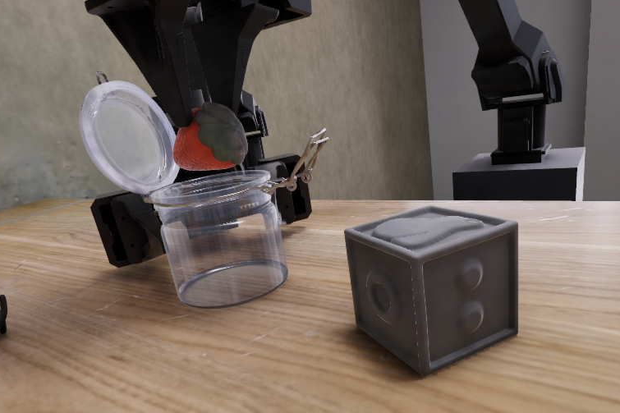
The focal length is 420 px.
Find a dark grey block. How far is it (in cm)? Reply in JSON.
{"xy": [419, 273], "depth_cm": 15.9}
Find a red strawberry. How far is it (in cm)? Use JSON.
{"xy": [213, 131], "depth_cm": 24.9}
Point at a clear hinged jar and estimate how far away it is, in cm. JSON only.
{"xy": [210, 236], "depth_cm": 25.1}
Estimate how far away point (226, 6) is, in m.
0.271
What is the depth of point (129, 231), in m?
0.344
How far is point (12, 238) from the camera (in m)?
0.607
